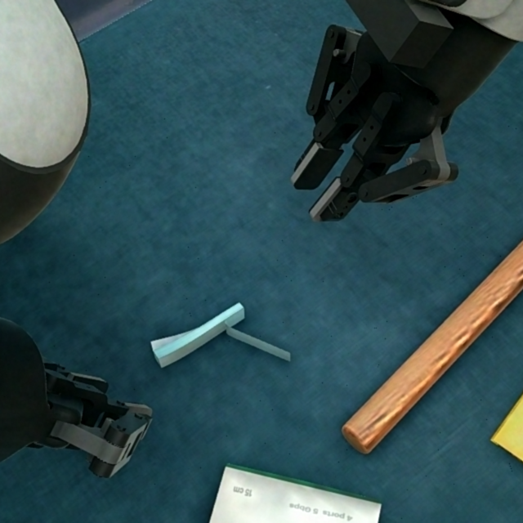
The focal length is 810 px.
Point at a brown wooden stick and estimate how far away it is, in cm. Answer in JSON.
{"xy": [448, 351], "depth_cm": 60.0}
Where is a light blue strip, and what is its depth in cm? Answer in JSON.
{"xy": [166, 352], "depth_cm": 60.3}
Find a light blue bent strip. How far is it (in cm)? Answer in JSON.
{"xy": [243, 336], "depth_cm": 61.7}
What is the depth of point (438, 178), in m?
0.464
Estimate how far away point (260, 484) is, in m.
0.553
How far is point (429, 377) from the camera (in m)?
0.593
